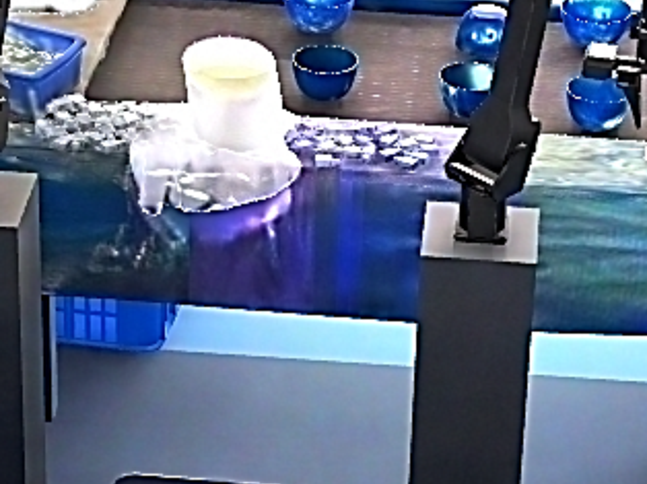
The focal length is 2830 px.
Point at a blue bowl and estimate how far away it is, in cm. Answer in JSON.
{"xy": [330, 9], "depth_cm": 392.5}
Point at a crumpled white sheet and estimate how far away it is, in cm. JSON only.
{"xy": [202, 171], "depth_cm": 354.3}
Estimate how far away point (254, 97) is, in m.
3.54
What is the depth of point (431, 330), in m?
3.46
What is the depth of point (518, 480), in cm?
357.2
